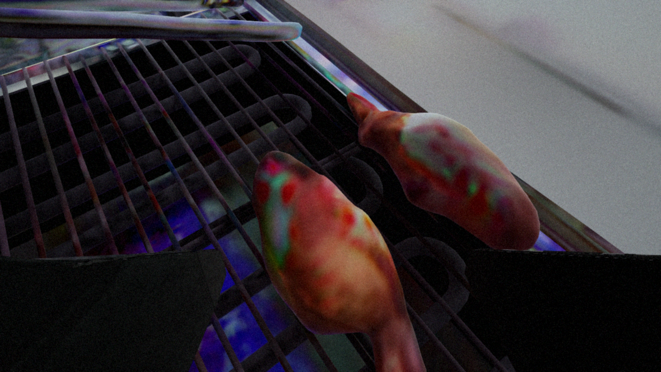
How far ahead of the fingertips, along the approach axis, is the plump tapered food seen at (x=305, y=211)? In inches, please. That'd be 1.7 in.
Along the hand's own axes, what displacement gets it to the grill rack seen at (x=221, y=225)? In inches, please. In the end effector's own frame, reaching the grill rack seen at (x=221, y=225) takes a move of 2.9 in to the left, 2.0 in down and 2.9 in forward.
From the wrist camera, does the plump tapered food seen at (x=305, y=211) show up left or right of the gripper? For the plump tapered food seen at (x=305, y=211), it's left.
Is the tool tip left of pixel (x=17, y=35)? no
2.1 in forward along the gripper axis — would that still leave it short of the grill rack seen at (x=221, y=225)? yes
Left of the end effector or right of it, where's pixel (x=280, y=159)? Pretty sure it's left.
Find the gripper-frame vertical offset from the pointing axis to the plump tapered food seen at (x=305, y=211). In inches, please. The up/down offset of the plump tapered food seen at (x=305, y=211) from the tool axis, in gripper coordinates, is 0.7 in down.
